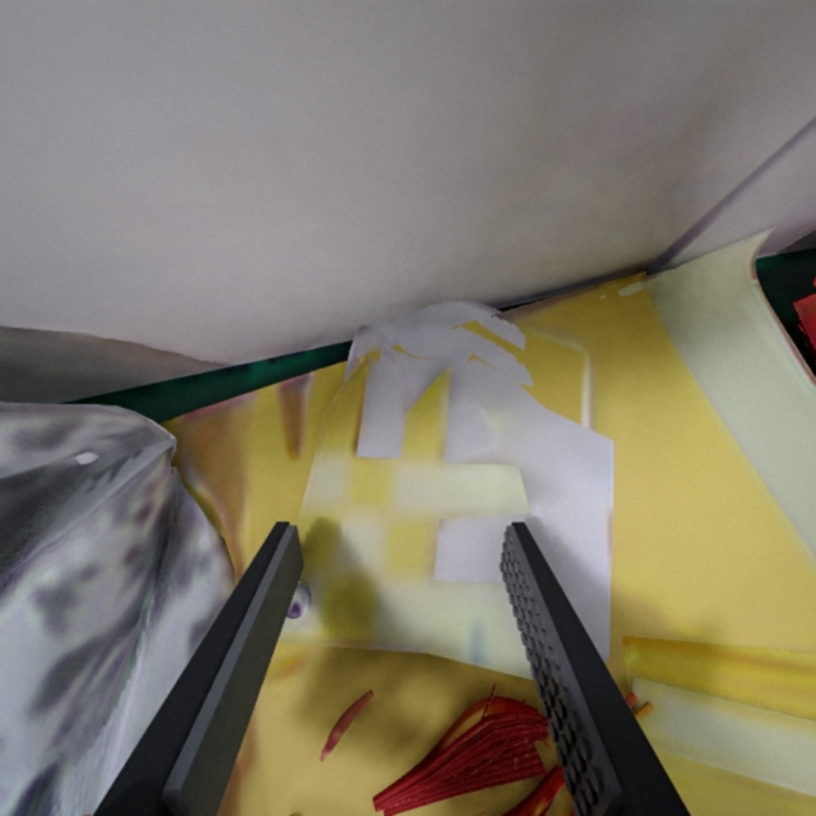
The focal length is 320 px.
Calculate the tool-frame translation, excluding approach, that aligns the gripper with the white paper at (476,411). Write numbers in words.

right by thirty-three millimetres; up by thirty-three millimetres

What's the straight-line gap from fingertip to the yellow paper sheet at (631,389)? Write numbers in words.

one hundred twenty-three millimetres

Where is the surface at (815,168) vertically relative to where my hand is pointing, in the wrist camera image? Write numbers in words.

up by one hundred twenty-six millimetres

